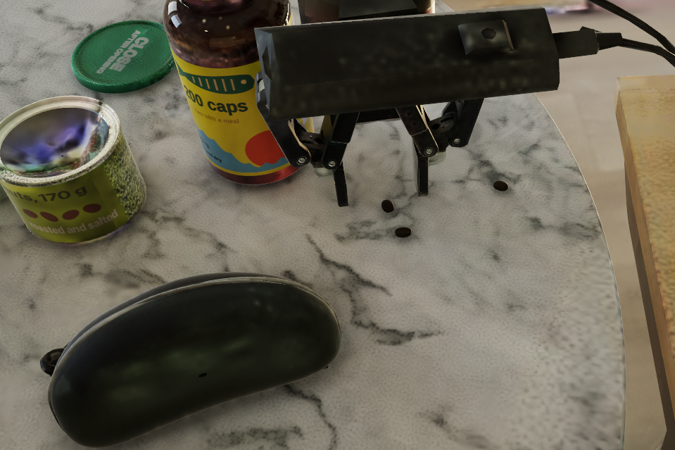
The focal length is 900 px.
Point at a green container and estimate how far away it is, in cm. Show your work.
Pixel: (85, 205)
Edge pixels: (36, 101), (93, 242)
Apparent size = sqrt((93 - 36)^2 + (242 - 101)^2) = 152 px
Real size ≈ 10.5 cm
Depth = focal length * real size / apparent size = 900 * 10.5 / 152 = 62.2 cm
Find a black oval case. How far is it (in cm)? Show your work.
Pixel: (129, 360)
Edge pixels: (47, 397), (324, 298)
Apparent size = sqrt((324 - 47)^2 + (397 - 298)^2) = 294 px
Real size ≈ 15.6 cm
Depth = focal length * real size / apparent size = 900 * 15.6 / 294 = 47.8 cm
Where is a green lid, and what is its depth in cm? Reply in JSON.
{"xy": [112, 47], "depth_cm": 73.4}
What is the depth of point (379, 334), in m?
0.556
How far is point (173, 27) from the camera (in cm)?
54.9
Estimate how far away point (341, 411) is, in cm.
52.3
